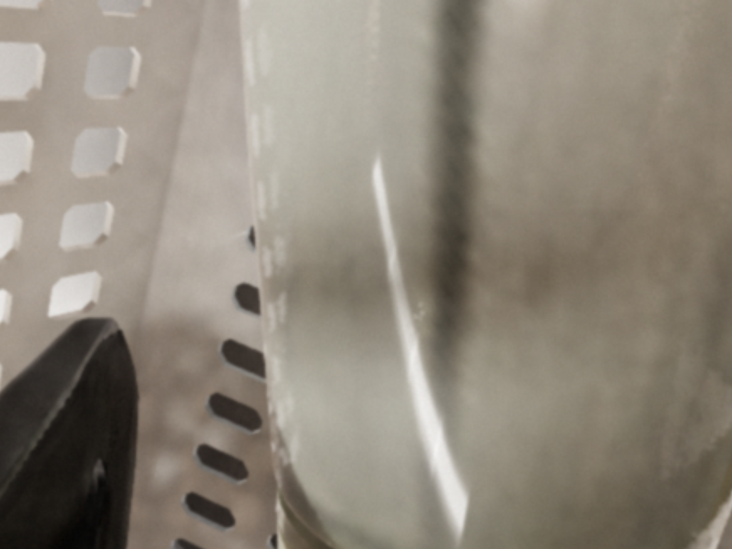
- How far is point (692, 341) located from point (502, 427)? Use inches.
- About 0.6in
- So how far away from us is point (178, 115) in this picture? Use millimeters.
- About 126mm
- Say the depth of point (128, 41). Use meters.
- About 0.114m
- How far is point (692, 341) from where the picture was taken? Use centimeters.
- About 7.3cm
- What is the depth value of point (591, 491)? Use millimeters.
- About 78mm
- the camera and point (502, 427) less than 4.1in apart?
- Yes
